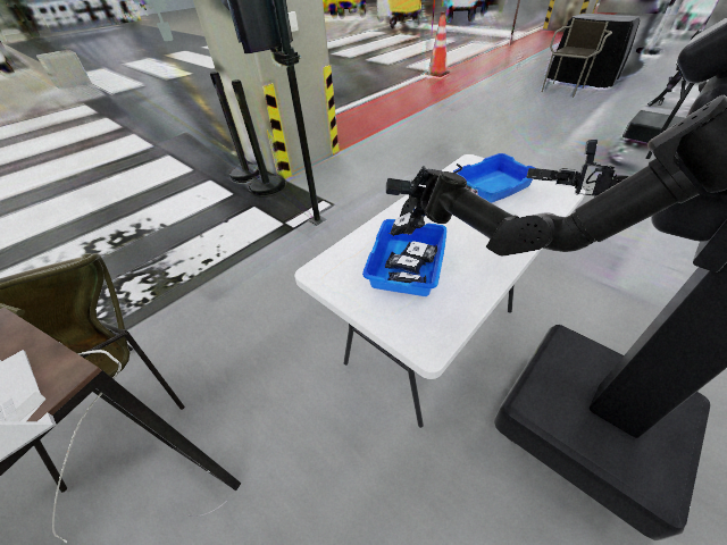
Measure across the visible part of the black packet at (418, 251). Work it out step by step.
True span ≈ 11.6 cm
Endpoints: (403, 250), (436, 254)
Span in the image = √((436 − 403)² + (254 − 250)²) = 33 px
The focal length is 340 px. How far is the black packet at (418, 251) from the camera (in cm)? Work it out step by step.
Distance = focal length × true span ÷ span in the image = 340 × 11.6 ÷ 33 = 119.5 cm
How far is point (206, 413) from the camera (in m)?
1.619
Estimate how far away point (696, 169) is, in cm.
57.5
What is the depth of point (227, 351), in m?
1.867
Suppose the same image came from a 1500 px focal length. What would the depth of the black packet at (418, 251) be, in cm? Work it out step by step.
Distance = focal length × true span ÷ span in the image = 1500 × 11.6 ÷ 33 = 527.3 cm
